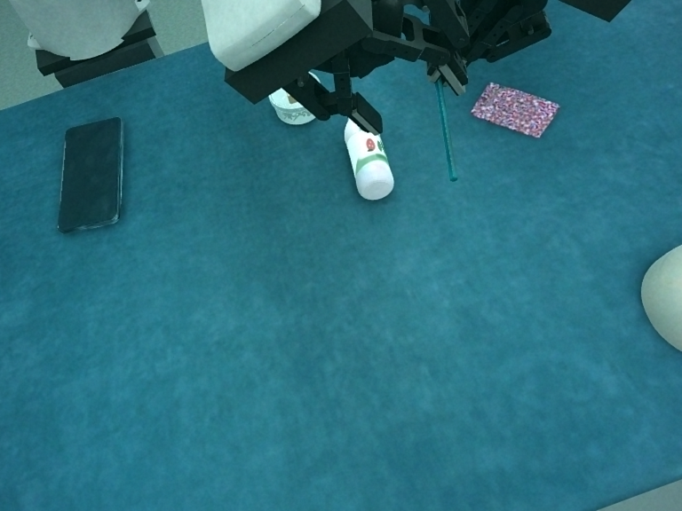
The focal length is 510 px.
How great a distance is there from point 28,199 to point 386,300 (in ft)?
1.50

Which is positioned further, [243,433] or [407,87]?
[407,87]

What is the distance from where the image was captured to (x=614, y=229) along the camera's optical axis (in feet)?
1.67

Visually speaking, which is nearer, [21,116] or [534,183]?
[534,183]

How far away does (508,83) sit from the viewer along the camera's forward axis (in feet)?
2.03

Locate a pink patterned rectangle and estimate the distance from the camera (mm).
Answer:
[495,109], 598 mm

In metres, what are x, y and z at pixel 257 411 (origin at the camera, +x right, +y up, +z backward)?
(-0.075, -0.142, -0.467)

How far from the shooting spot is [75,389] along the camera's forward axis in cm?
49.9

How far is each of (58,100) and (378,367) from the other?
57.7 centimetres

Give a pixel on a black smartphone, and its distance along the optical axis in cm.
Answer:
(93, 186), 60.9 cm

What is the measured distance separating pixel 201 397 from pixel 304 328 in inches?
4.51

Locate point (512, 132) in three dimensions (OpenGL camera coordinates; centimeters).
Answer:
(19.5, 13.9, -58.2)

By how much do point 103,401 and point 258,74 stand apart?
35.7 centimetres

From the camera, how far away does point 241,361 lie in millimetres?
491

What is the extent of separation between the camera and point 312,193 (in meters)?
0.58

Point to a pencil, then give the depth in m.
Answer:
[441, 98], 0.496 m

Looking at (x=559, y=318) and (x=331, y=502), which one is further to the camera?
(x=559, y=318)

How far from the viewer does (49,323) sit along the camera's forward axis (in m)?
0.54

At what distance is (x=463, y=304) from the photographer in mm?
491

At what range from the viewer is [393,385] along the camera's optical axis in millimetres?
462
